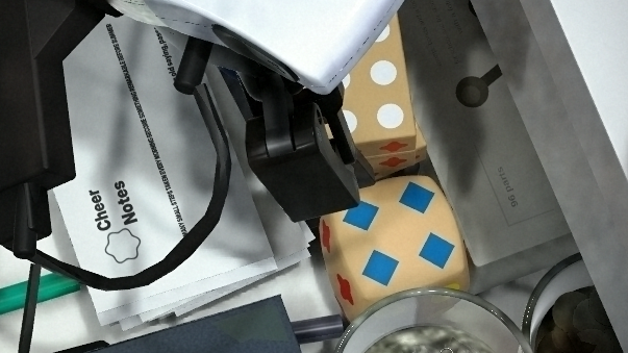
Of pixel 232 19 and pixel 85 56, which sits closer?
pixel 232 19

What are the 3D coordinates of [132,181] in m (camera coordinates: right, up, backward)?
(-0.075, -0.002, -1.125)

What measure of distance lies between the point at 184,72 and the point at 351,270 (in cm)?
19.8

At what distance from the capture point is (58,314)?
1.141 m

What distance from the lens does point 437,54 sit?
3.779 feet

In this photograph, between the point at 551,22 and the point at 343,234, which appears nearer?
the point at 551,22

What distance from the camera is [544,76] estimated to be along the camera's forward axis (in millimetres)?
1029

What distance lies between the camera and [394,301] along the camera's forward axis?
108.5 cm

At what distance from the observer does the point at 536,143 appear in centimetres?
107.0

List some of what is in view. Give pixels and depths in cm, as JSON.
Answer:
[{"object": "flash card", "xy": [109, 319], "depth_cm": 110.8}]

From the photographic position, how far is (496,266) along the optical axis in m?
1.125

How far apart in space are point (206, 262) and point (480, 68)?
0.144m

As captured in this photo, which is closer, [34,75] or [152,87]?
[34,75]

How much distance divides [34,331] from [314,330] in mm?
117

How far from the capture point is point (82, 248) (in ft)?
3.656

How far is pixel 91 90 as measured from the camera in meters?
1.136

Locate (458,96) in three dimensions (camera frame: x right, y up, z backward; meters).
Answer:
(0.061, 0.034, -1.145)

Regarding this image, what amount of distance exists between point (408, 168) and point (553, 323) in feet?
0.292
